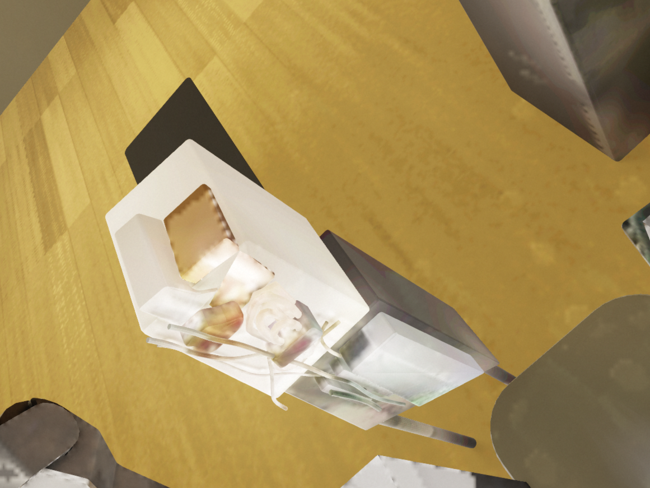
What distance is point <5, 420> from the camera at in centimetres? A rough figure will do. 35 centimeters
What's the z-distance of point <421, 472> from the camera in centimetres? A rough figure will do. 67 centimeters
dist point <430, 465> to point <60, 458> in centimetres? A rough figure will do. 49 centimeters
